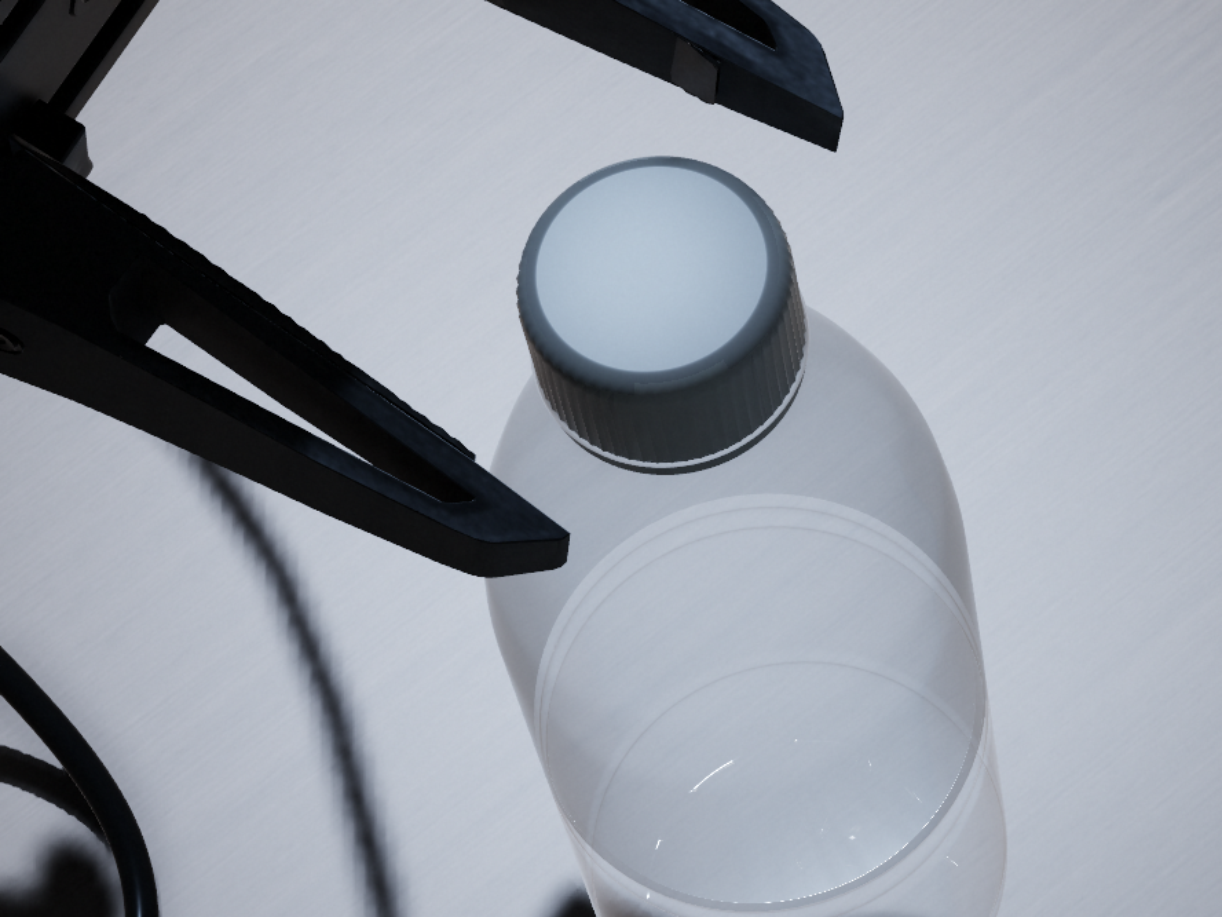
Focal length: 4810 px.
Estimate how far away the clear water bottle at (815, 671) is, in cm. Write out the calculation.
Real span ≈ 5.5 cm
Endpoints: (532, 741), (979, 631)
Apparent span = √((979 - 532)² + (741 - 631)²) = 460 px
Depth = focal length · real span / apparent span = 4810 · 5.5 / 460 = 57.5 cm
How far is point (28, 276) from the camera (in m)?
0.495
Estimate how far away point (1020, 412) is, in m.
0.703
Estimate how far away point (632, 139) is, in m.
0.730
